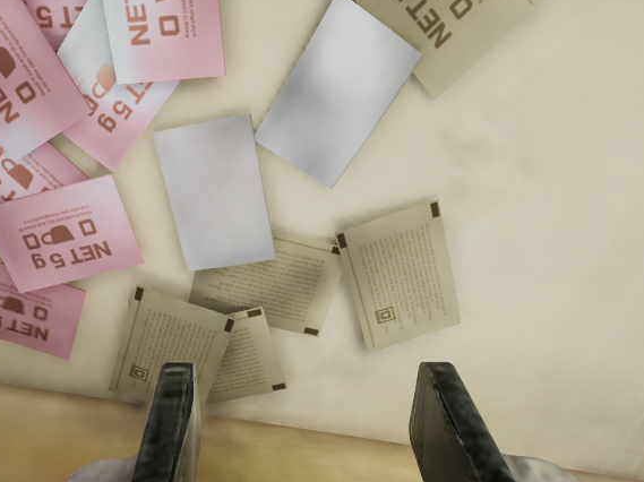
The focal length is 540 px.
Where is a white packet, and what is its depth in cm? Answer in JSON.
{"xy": [222, 166], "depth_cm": 21.2}
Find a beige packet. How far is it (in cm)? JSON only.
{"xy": [408, 275], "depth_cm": 23.5}
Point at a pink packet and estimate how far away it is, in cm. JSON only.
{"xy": [8, 52], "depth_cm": 19.1}
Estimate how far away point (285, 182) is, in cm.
22.1
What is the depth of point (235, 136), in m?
0.208
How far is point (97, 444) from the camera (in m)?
0.243
